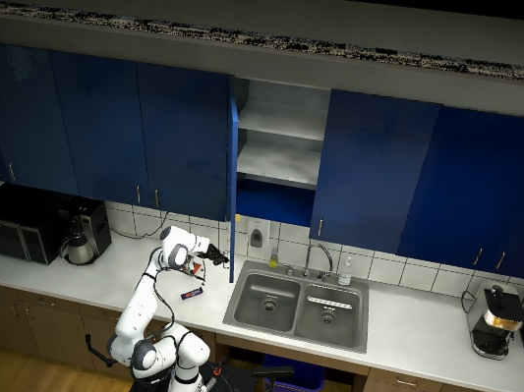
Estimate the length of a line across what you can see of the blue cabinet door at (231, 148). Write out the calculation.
Real size ≈ 88.4 cm
Edge pixels: (228, 269), (233, 82)
Size in pixels = √((233 − 228)² + (269 − 82)²) = 187 px
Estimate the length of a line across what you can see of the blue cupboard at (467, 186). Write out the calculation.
Real size ≈ 43.3 cm
Edge pixels: (420, 172), (514, 200)
Size in pixels = √((514 − 420)² + (200 − 172)²) = 98 px
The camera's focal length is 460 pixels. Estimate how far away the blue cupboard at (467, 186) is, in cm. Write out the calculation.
Depth = focal length × real size / size in pixels = 460 × 43.3 / 98 = 203.2 cm
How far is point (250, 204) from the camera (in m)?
2.535
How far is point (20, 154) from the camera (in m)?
2.552
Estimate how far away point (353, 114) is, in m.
2.007
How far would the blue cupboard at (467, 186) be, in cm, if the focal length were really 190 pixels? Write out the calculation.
Depth = focal length × real size / size in pixels = 190 × 43.3 / 98 = 83.9 cm
